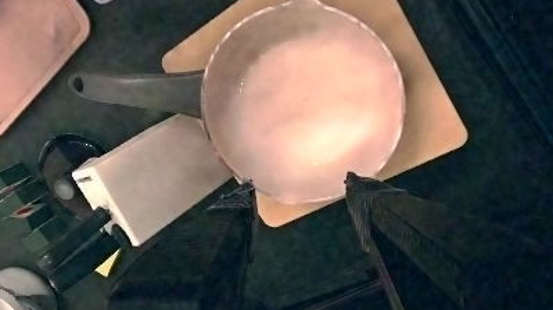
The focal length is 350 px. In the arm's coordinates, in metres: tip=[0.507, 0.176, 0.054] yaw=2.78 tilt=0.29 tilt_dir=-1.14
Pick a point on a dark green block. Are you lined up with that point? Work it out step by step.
Dark green block: pixel (17, 173)
Spot straight below the gripper: (313, 125)
Gap right in the image ≈ -0.370 m
Gap up in the image ≈ -0.081 m
Image right, in the arm's axes = (cos(yaw), sin(yaw)) = (cos(2.78), sin(2.78)) = (-0.935, 0.354)
Image up, in the arm's axes = (-sin(yaw), cos(yaw)) = (-0.354, -0.935)
Move = gap right × image right + gap up × image up = -0.370 × (-0.935, 0.354) + (-0.081) × (-0.354, -0.935) = (0.375, -0.055) m
Goal = tip + move = (0.507, 0.176) + (0.375, -0.055) = (0.882, 0.121) m
Length of the move = √(0.375² + (-0.055)²) = 0.379 m
Lined up (within 0.02 m)? 0.379 ≥ 0.02, so no
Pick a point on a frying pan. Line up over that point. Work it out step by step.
Frying pan: pixel (331, 118)
Spot straight below the gripper: (313, 125)
Gap right in the image ≈ 0.011 m
Gap up in the image ≈ 0.004 m
Image right, in the arm's axes = (cos(yaw), sin(yaw)) = (cos(2.78), sin(2.78)) = (-0.935, 0.354)
Image up, in the arm's axes = (-sin(yaw), cos(yaw)) = (-0.354, -0.935)
Move = gap right × image right + gap up × image up = 0.011 × (-0.935, 0.354) + 0.004 × (-0.354, -0.935) = (-0.012, 0.000) m
Goal = tip + move = (0.507, 0.176) + (-0.012, 0.000) = (0.495, 0.176) m
Length of the move = √((-0.012)² + 0.000²) = 0.012 m
Lined up before the move (within 0.02 m)? 0.012 < 0.02, so yes
